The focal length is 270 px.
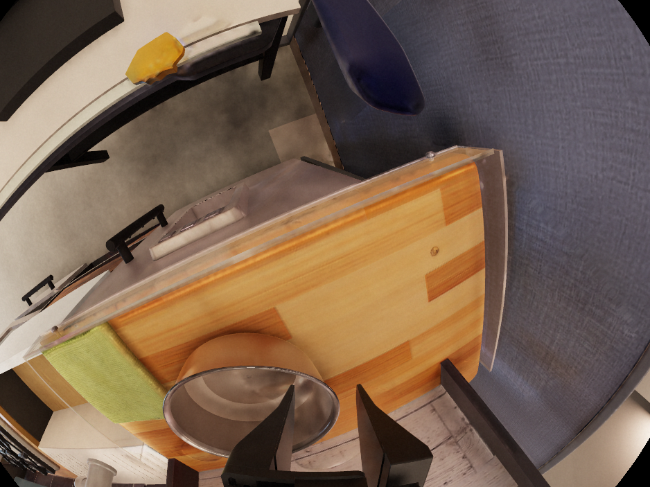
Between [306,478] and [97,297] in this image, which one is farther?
[97,297]

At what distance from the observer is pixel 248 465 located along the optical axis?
0.08 m

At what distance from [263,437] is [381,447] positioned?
0.06 m

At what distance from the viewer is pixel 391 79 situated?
0.325 ft

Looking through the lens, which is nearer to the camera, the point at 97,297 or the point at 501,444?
the point at 501,444

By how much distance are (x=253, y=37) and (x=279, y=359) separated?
0.18 m

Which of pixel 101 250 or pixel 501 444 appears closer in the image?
pixel 501 444

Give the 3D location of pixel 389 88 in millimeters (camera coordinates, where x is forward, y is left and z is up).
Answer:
(100, -28, 68)

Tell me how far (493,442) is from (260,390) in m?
0.22

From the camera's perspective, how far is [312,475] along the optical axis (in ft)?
0.26

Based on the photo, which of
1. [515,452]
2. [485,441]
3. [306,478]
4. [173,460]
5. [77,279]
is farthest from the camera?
[77,279]

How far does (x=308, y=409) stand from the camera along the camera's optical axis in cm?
18.5

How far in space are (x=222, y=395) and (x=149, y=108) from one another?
0.48m

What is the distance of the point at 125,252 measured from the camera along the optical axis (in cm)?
25.7

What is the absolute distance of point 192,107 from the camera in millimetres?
532

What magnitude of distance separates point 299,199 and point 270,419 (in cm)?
16.5

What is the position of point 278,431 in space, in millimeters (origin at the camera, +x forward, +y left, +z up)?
(108, 23, -94)

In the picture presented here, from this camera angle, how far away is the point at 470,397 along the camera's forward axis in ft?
0.64

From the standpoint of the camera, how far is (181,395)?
0.490 ft

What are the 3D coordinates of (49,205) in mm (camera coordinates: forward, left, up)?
(473, 808, 111)

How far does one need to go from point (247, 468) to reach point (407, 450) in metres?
0.07

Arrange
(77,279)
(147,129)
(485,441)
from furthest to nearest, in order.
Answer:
1. (147,129)
2. (77,279)
3. (485,441)

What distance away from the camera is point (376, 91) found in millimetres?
100
